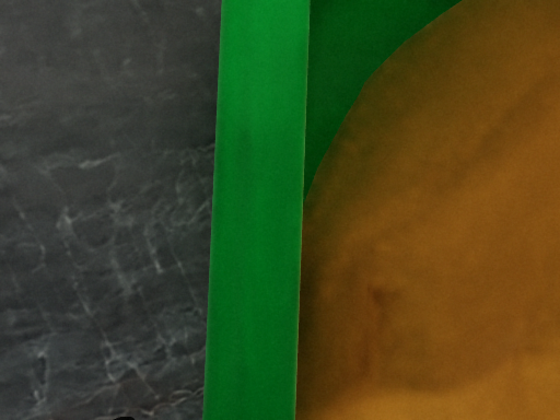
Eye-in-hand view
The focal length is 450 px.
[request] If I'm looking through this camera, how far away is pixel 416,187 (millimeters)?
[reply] 105
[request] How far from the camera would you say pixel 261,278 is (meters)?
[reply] 0.07
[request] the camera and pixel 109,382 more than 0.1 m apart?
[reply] Yes.
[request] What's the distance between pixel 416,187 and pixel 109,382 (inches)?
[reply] 5
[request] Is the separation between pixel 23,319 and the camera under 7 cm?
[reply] No.
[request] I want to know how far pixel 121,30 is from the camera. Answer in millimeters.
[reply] 167
